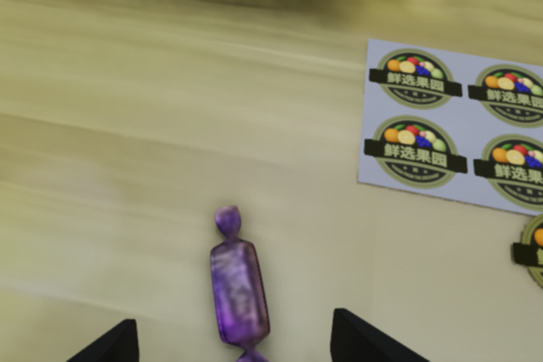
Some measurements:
Prompt: How much lateral travel brings the tool tip in line with the label sheet located at [447, 153]? I need it in millimeters. Answer in a sentence.
Response: It's 121 millimeters to the right.

Prompt: Give me the in-plane correction for aiming the gripper at the spot at pixel [400, 81]. I need it in millimeters. Answer in a sentence.
Response: Move 104 millimeters to the right and 58 millimeters up.

Prompt: Report the distance the purple wrapped candy located at [247, 317] lies ahead of the fingertips along the gripper's heading. I need it in millimeters. Tell me briefly.
Response: Around 49 millimeters to go.

